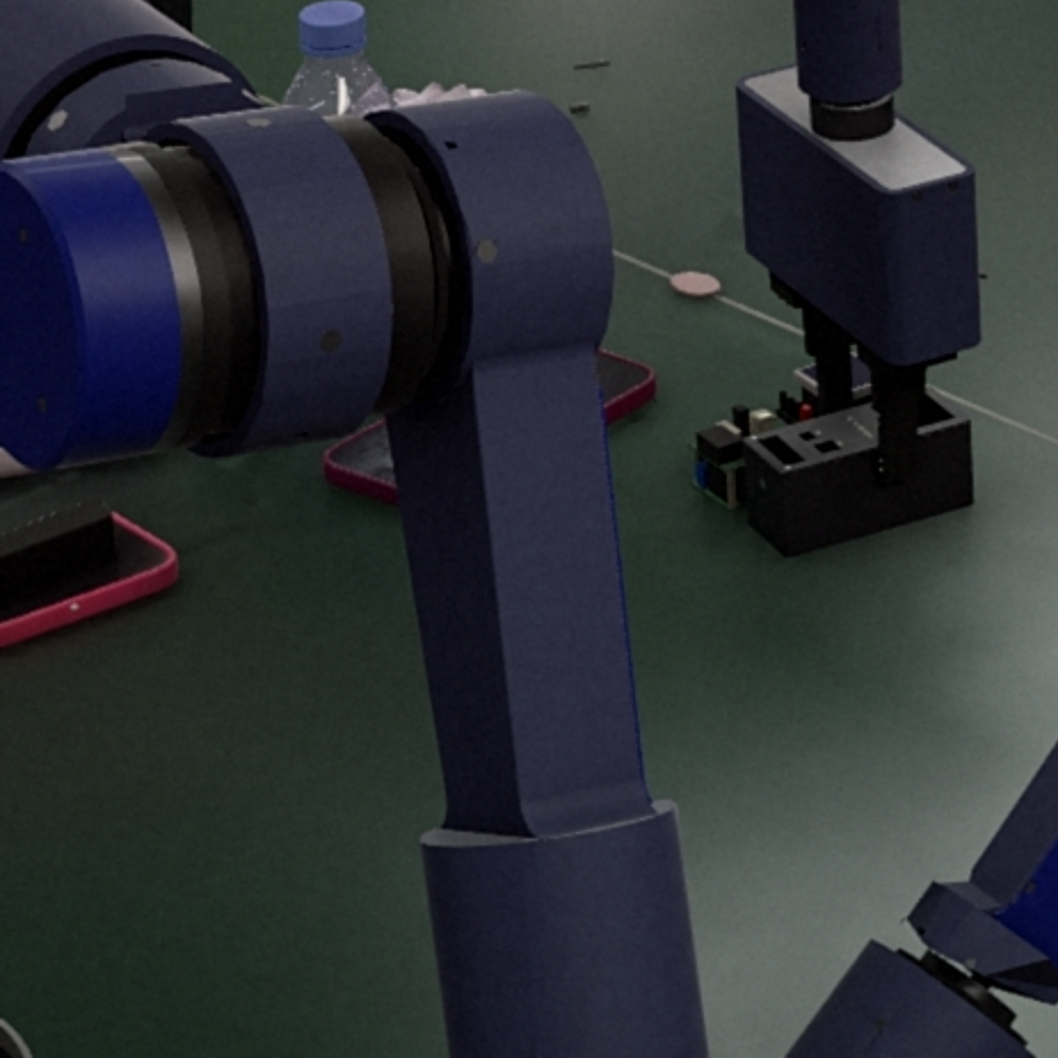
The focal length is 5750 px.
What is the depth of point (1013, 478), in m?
2.625
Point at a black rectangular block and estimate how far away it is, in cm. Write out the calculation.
Position in the image: (78, 544)
Edges: (43, 519), (63, 570)
Apparent size = sqrt((63 - 43)**2 + (570 - 519)**2) = 55 px
True size ~ 2.5 cm
Distance = focal length * true size / apparent size = 5750 * 2.5 / 55 = 261.4 cm
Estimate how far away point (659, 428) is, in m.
2.690
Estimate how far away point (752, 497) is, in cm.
258.6
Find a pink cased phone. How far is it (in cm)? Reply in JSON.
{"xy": [149, 565], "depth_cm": 257.6}
